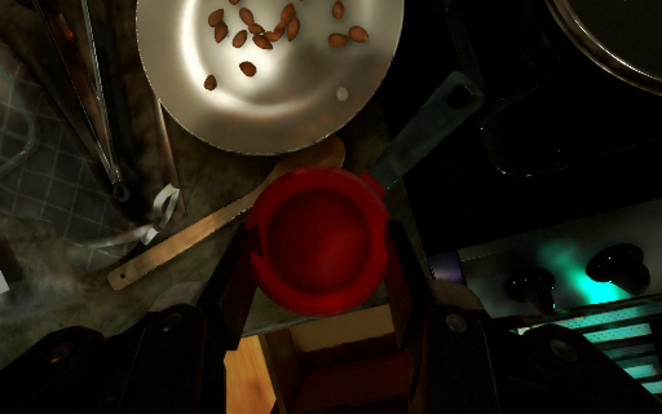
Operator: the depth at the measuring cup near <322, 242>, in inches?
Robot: 4.6
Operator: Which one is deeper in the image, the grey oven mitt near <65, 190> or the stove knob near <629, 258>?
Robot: grey oven mitt
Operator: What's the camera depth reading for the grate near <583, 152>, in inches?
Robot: 7.4
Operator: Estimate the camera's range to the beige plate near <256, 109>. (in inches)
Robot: 10.0
